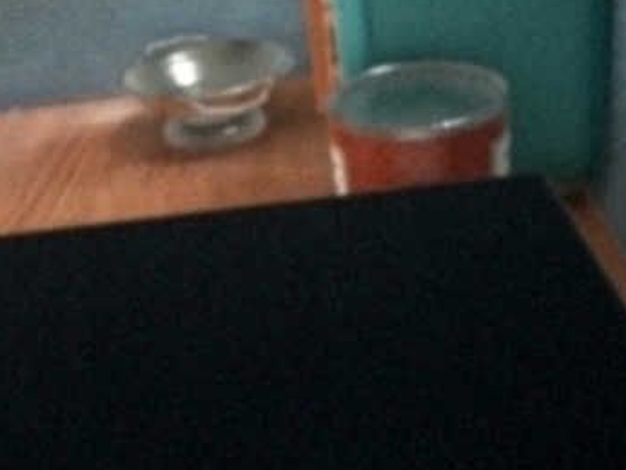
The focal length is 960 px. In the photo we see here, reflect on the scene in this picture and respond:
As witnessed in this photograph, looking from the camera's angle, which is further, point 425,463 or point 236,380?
point 236,380

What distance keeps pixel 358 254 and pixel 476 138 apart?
13.2 cm

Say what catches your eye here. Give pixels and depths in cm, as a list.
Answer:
- silver container (162, 86): 58.8 cm

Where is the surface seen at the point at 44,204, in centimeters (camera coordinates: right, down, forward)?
(-14.7, -1.7, 51.5)

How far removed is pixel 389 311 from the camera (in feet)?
0.664

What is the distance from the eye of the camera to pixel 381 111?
359mm

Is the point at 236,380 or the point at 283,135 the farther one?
the point at 283,135

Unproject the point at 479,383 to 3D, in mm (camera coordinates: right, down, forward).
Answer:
(30, 27, 179)

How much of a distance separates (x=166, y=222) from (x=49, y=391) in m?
0.070

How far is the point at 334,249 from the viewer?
0.227 m

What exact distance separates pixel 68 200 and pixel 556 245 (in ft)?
1.154

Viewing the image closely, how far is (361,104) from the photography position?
36.6 centimetres

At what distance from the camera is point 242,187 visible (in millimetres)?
506

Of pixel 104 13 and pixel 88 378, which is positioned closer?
pixel 88 378

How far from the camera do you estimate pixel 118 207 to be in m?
0.501

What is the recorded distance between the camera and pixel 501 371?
18.2 centimetres

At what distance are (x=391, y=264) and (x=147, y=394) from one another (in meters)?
0.064

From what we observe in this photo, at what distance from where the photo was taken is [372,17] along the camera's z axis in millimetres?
392
